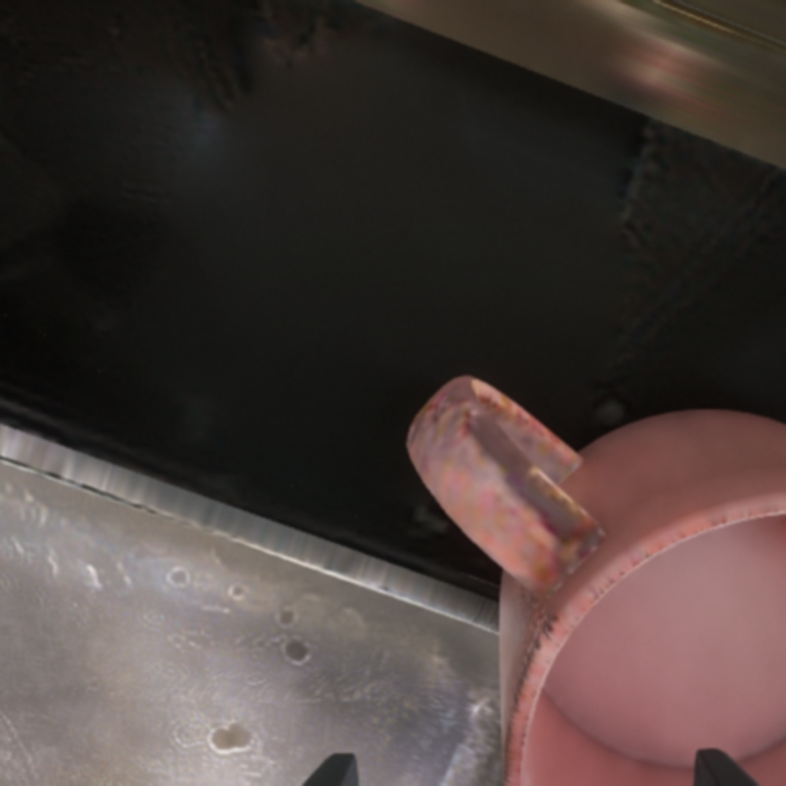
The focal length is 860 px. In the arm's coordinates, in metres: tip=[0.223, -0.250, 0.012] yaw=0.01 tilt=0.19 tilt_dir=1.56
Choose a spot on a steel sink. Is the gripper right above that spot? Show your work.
Steel sink: pixel (202, 511)
Going straight down, the gripper lands at: (524, 768)
Error right in the picture ≈ -0.062 m
Error up in the picture ≈ 0.015 m
Picture right, in the arm's axes = (cos(yaw), sin(yaw)) = (cos(0.01), sin(0.01)) = (1.000, 0.010)
Picture up, in the arm's axes = (-sin(yaw), cos(yaw)) = (-0.010, 1.000)
Move = error right × picture right + error up × picture up = -0.062 × (1.000, 0.010) + 0.015 × (-0.010, 1.000) = (-0.062, 0.014) m
New position = tip + move = (0.223, -0.250) + (-0.062, 0.014) = (0.161, -0.236) m
Distance to move = √((-0.062)² + 0.014²) = 0.064 m
Lined up (within 0.02 m)? 0.064 ≥ 0.02, so no
